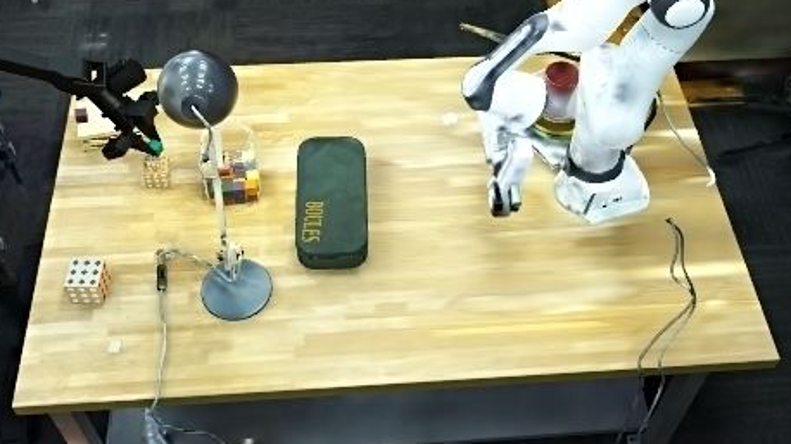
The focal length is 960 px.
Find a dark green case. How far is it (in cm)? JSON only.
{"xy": [334, 235], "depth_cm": 206.6}
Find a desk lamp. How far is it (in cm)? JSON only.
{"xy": [194, 92], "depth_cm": 174.6}
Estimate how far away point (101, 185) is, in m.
2.225
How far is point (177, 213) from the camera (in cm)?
218.1
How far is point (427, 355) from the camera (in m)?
1.969
